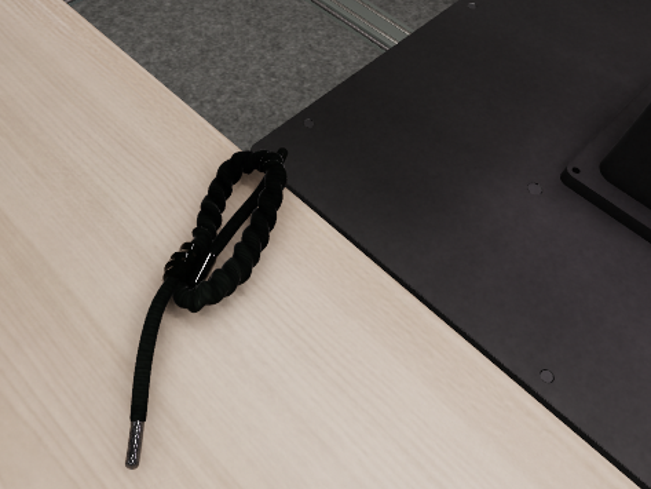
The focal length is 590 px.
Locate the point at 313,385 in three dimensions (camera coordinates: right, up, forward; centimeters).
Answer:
(-0.4, -4.3, 17.8)

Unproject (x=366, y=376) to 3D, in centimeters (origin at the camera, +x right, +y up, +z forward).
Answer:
(1.2, -4.1, 18.2)

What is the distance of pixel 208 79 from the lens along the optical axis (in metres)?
1.114

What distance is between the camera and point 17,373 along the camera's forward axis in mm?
166

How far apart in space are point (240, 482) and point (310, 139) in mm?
375

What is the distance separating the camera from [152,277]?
0.189 m

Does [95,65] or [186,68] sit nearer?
[95,65]

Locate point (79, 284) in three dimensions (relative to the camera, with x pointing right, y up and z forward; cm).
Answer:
(-8.1, -1.3, 18.4)

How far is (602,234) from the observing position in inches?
19.19

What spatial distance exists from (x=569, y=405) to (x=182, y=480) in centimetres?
32.2

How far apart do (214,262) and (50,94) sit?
10.7 centimetres

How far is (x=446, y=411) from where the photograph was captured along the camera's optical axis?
0.590 feet

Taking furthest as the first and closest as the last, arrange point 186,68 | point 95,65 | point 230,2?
1. point 230,2
2. point 186,68
3. point 95,65

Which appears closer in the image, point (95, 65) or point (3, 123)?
point (3, 123)

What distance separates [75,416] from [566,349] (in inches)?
14.12

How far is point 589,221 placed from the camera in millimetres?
493

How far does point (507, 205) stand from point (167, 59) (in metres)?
0.851

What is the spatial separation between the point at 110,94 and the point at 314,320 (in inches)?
4.93

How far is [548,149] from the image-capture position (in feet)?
1.737

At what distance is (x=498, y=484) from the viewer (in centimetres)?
17.1

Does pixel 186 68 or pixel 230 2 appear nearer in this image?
pixel 186 68

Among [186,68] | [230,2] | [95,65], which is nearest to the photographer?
[95,65]

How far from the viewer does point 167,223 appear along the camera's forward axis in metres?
0.201
